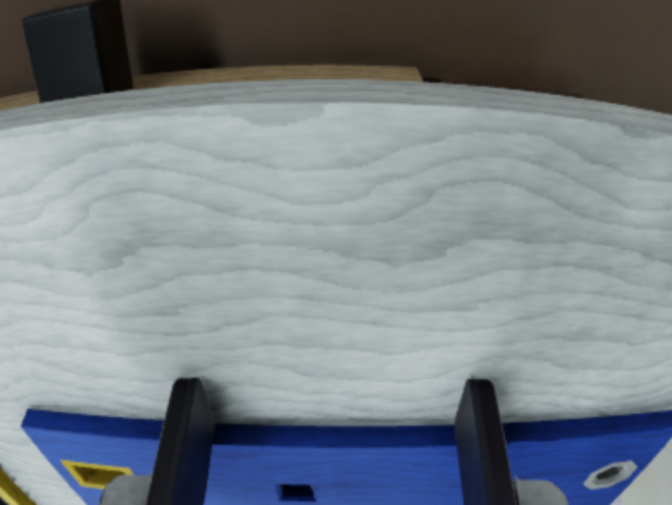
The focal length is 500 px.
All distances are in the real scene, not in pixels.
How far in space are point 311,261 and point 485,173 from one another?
0.118 ft

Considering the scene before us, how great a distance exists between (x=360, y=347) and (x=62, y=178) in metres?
0.072

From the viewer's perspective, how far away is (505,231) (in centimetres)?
9.0

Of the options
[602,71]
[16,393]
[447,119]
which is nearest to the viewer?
[447,119]

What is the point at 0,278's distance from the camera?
9.8 centimetres

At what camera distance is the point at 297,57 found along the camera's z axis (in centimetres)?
15.4

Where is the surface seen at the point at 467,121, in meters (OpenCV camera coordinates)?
(0.021, -0.021, 0.077)

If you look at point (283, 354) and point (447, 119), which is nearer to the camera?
point (447, 119)

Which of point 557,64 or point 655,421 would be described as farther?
point 557,64

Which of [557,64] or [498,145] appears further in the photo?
[557,64]

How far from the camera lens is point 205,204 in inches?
3.44

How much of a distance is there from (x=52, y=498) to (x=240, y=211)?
17.5 cm

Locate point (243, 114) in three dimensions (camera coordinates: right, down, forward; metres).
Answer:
(-0.015, -0.022, 0.077)

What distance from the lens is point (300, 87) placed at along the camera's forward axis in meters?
0.082

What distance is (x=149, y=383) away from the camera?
11.9 centimetres

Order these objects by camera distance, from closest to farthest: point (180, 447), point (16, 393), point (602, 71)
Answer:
point (180, 447), point (16, 393), point (602, 71)

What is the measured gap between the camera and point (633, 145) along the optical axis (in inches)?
3.06

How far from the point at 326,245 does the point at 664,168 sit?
6.6cm

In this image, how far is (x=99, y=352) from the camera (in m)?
0.112

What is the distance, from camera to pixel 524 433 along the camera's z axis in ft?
0.413

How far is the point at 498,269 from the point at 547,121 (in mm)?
32

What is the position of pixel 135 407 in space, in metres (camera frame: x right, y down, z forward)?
(-0.056, 0.042, 0.126)

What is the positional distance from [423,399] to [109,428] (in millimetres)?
88
